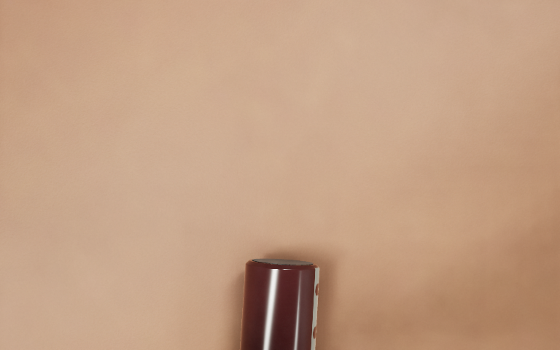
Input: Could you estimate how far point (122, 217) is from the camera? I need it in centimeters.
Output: 23.6
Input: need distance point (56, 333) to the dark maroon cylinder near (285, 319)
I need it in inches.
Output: 4.1
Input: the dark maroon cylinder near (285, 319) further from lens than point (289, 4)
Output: no
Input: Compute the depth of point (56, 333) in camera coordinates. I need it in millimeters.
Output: 232
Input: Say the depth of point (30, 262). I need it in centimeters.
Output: 23.5
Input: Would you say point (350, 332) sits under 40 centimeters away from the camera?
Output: yes
